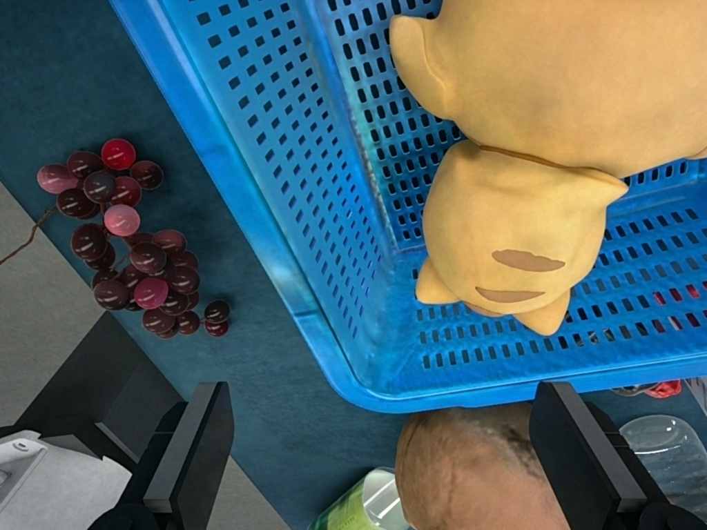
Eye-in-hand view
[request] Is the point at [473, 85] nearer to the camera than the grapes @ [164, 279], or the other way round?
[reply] The point at [473, 85] is the nearer one.
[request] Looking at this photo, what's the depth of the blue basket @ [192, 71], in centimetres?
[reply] It's 14.8 centimetres away.
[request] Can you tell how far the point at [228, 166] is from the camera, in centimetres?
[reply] Its depth is about 16.8 centimetres.
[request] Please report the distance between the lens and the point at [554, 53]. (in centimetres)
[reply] 14.9 centimetres or so.
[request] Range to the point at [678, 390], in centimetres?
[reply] 33.8 centimetres.
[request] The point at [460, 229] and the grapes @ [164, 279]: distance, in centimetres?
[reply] About 18.1 centimetres apart.
